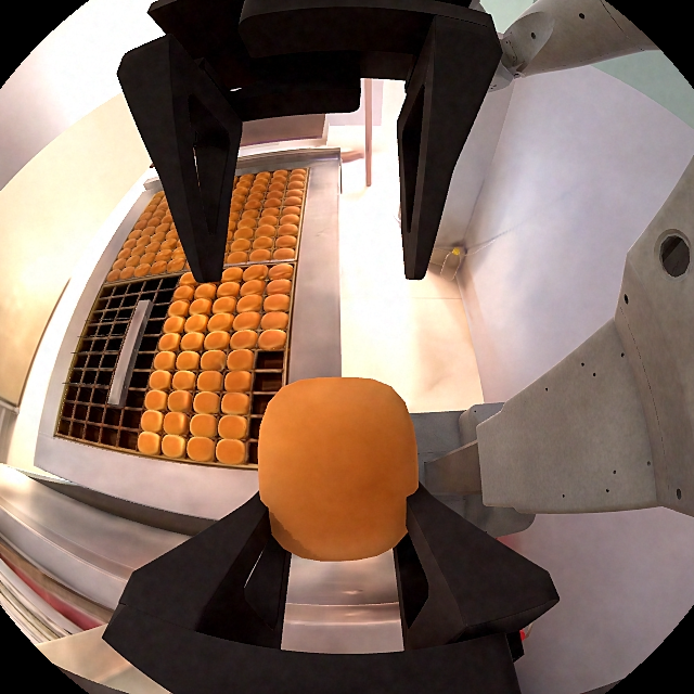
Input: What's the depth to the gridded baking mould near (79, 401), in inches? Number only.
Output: 21.6
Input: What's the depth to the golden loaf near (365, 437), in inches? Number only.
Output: 2.9
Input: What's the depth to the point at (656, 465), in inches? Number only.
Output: 5.1
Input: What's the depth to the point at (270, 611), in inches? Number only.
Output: 2.6
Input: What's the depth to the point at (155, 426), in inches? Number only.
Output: 20.5
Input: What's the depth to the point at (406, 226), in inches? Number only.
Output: 3.5
